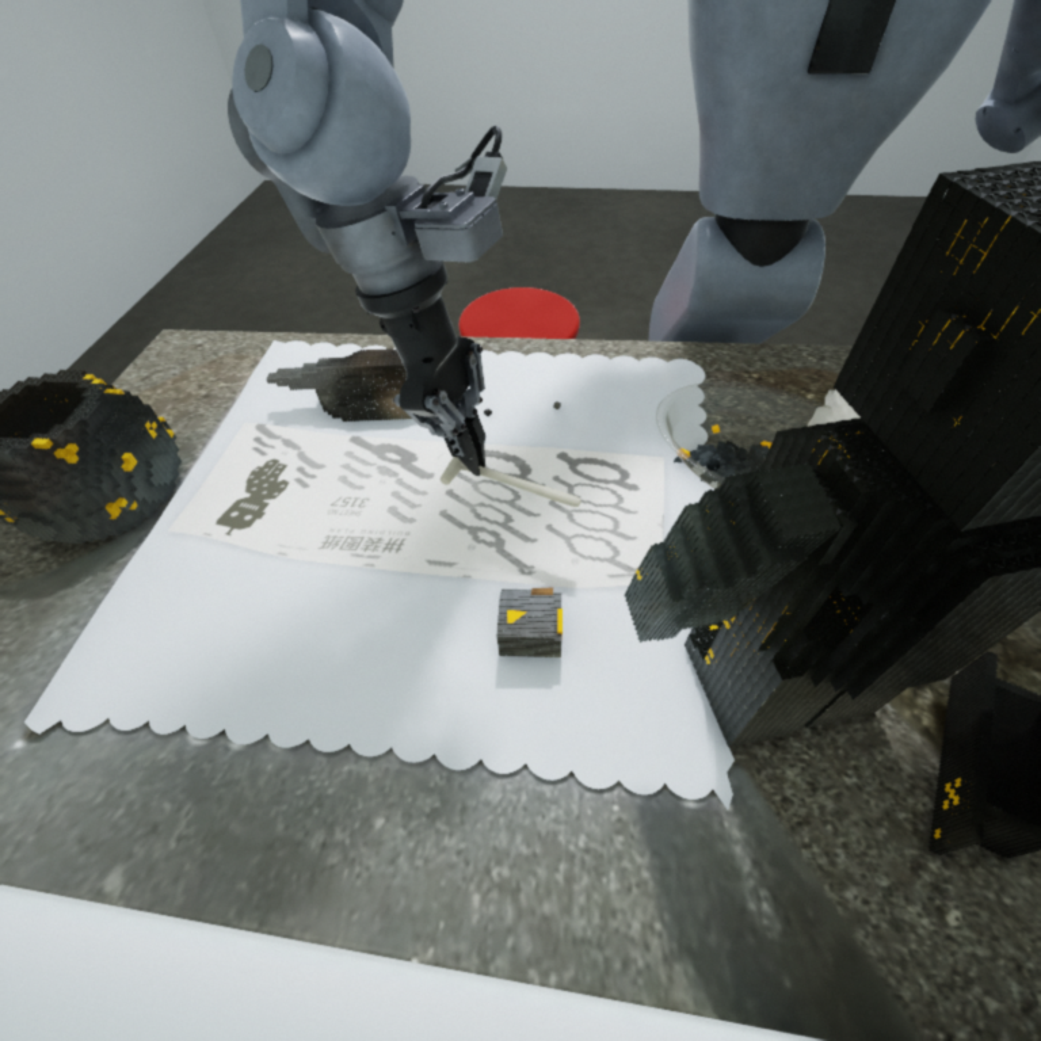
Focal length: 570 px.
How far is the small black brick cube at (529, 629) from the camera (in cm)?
49.5
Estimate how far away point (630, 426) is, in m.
0.696
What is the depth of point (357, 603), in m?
0.550
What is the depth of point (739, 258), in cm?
77.0
